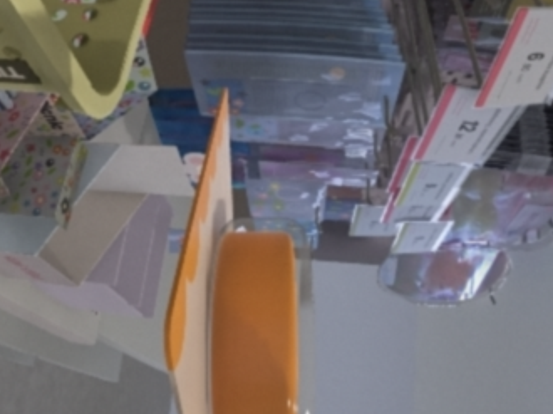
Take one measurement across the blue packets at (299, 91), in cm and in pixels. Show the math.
Real span: about 18.6 cm
Endpoints: (191, 82), (395, 100)
Span in the image = sqrt((395 - 191)^2 + (100 - 82)^2) = 205 px
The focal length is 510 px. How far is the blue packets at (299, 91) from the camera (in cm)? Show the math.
Distance = focal length * real span / span in the image = 510 * 18.6 / 205 = 46.3 cm
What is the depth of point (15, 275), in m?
0.48
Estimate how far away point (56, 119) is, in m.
0.38
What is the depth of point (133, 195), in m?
0.52
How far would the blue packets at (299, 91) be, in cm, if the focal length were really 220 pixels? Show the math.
Distance = focal length * real span / span in the image = 220 * 18.6 / 205 = 20.0 cm
